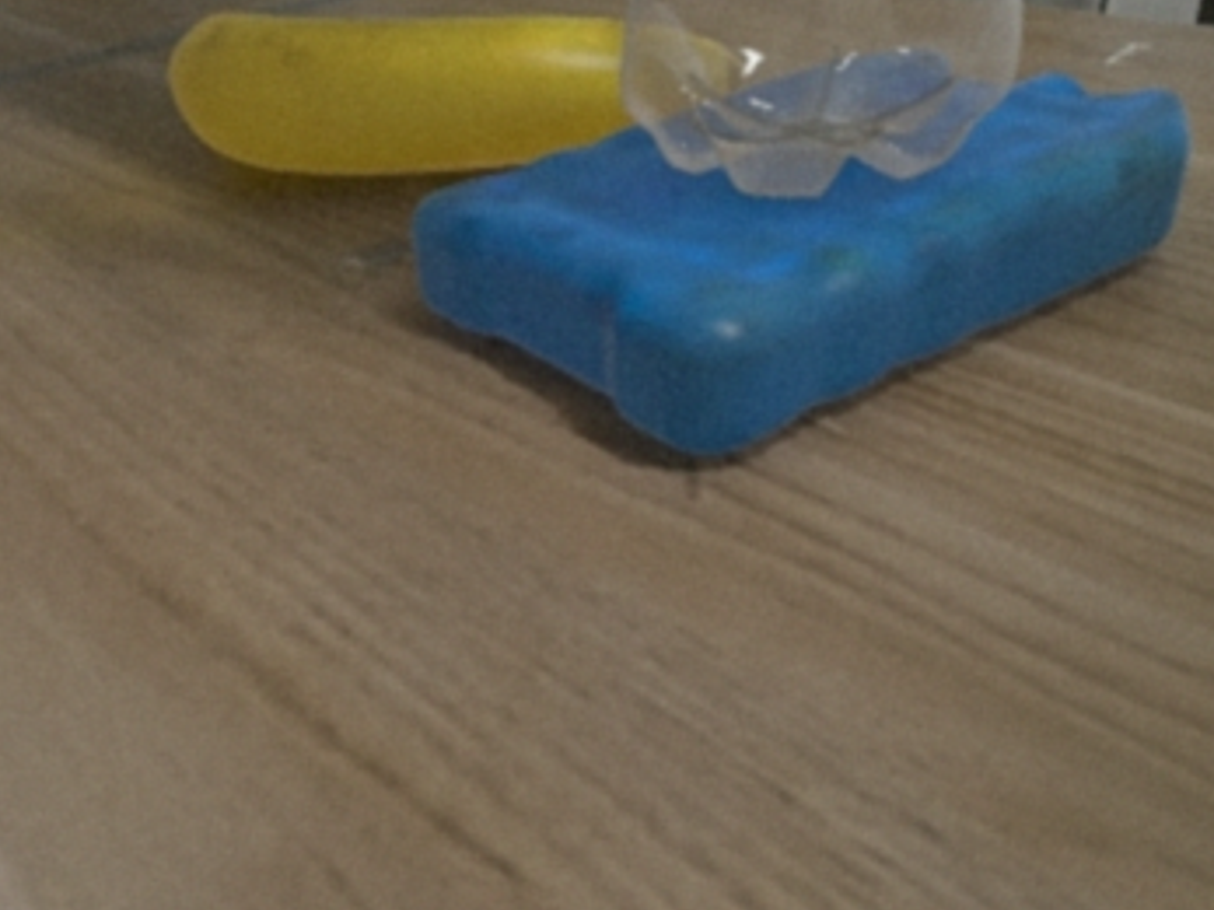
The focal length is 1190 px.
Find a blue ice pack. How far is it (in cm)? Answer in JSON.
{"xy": [708, 274], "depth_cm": 18.5}
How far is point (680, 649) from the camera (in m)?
0.150
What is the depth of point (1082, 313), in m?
0.213
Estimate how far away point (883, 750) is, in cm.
13.3
